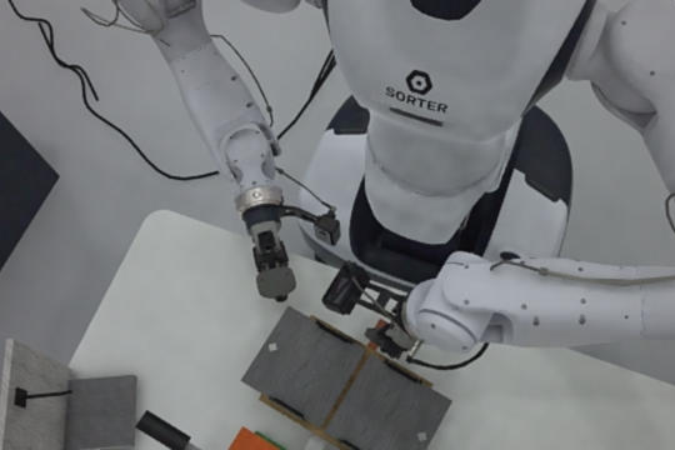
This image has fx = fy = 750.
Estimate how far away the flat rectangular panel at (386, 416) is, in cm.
110.2
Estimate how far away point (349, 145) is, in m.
1.75
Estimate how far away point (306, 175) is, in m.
1.75
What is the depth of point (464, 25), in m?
0.82
